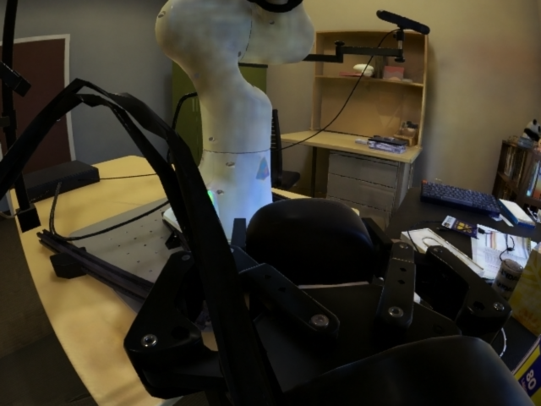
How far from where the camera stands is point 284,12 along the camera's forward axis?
0.290 metres

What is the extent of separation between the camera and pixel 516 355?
234 mm

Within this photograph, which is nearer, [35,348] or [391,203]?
[35,348]

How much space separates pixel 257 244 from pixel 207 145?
296 mm

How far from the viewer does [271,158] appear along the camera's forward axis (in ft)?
5.217

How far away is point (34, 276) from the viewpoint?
34.8 cm

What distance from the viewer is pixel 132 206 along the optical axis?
0.663 metres

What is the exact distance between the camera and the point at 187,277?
9.8cm

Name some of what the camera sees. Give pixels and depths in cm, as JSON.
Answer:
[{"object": "keyboard", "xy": [466, 201], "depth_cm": 74.6}, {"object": "flat box", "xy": [516, 209], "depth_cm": 73.1}]

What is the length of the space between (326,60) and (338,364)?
0.871 meters

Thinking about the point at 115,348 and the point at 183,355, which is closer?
the point at 183,355

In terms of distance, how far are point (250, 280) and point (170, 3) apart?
14.52 inches

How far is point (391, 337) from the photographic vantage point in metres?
0.070

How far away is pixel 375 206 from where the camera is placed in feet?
5.659

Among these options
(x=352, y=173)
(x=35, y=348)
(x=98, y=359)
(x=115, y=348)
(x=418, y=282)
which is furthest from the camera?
(x=352, y=173)

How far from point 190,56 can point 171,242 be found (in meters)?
0.326

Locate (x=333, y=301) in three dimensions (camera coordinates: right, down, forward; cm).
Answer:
(2.2, 3.5, 9.0)

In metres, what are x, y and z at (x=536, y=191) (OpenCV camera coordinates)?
(1.548, -0.066, 1.018)
